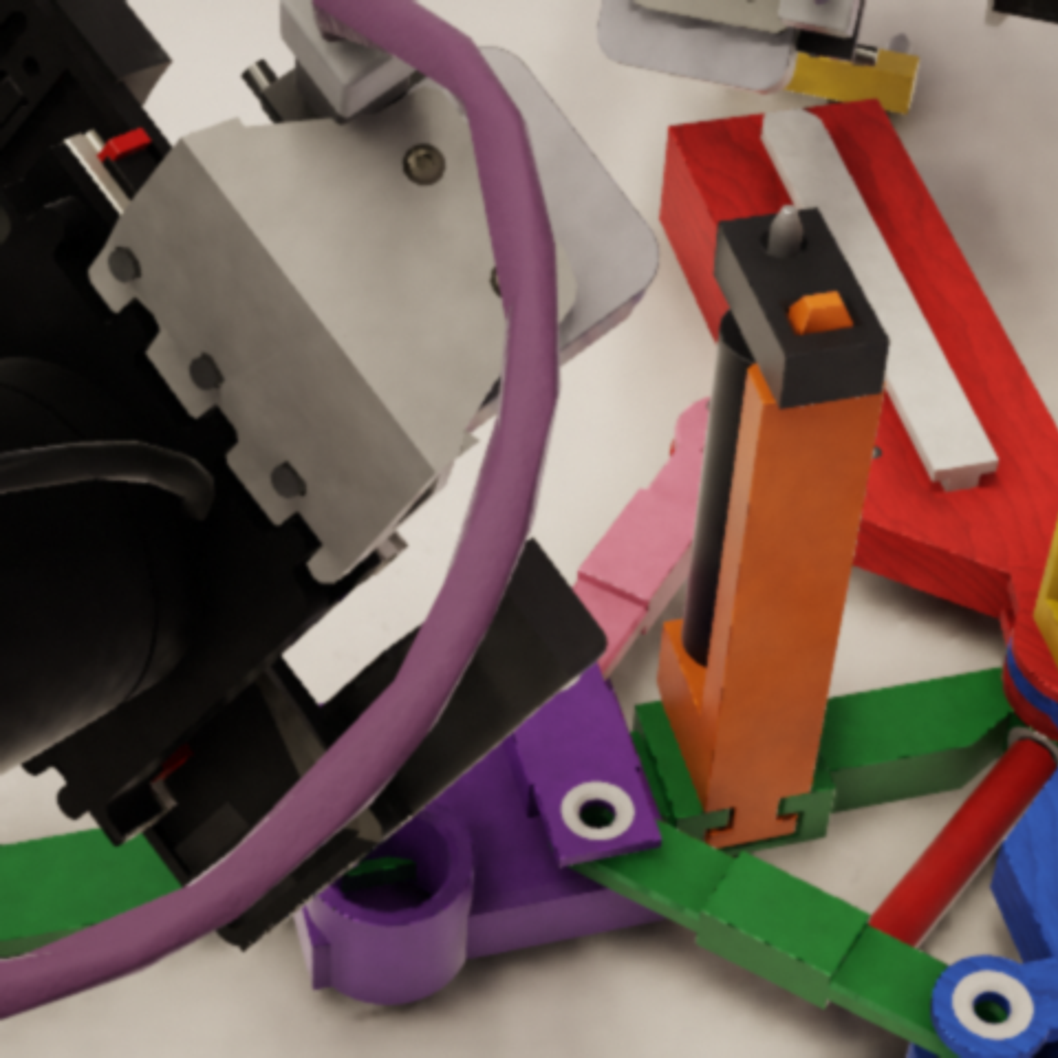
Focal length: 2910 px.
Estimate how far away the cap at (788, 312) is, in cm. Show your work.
Physical size ~ 2.4 cm
Endpoints: (743, 335), (857, 279)
Size in pixels = sqrt((857 - 743)**2 + (335 - 279)**2) = 127 px
Depth = focal length * physical size / size in pixels = 2910 * 2.4 / 127 = 55.0 cm
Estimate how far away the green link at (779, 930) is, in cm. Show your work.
Physical size ~ 2.1 cm
Endpoints: (758, 974), (804, 881)
Size in pixels = sqrt((804 - 758)**2 + (974 - 881)**2) = 104 px
Depth = focal length * physical size / size in pixels = 2910 * 2.1 / 104 = 58.8 cm
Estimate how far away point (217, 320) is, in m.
0.417
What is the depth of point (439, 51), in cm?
34.0
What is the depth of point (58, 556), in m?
0.422
